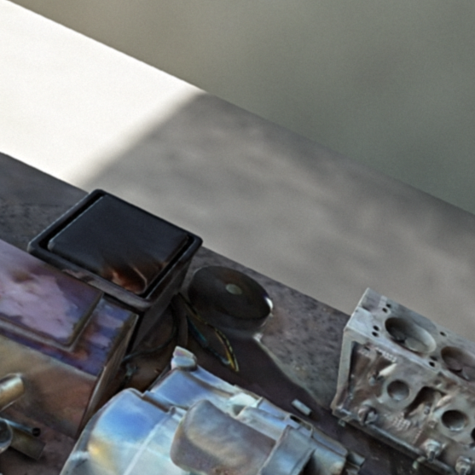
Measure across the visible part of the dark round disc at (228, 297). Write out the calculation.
Actual size ≈ 11.7 cm
Edges: (191, 278), (267, 317)
Apparent size = √((267 − 191)² + (317 − 278)²) = 85 px
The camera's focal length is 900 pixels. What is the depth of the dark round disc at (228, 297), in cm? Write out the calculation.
Distance = focal length × actual size / apparent size = 900 × 11.7 / 85 = 123.9 cm
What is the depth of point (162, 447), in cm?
73.6
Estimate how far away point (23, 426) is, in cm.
93.8
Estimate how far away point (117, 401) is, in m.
0.764
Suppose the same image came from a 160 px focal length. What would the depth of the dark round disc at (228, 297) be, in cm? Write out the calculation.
Distance = focal length × actual size / apparent size = 160 × 11.7 / 85 = 22.0 cm
